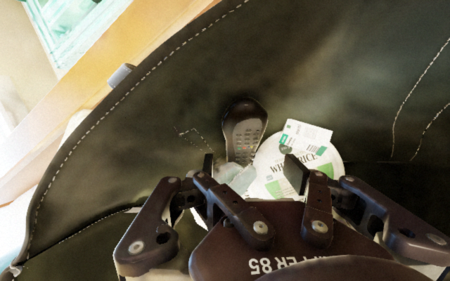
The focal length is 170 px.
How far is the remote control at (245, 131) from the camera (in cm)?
24.1
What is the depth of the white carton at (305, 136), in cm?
25.8
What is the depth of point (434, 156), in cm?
20.9
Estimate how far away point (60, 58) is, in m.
0.380
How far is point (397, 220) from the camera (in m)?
0.082
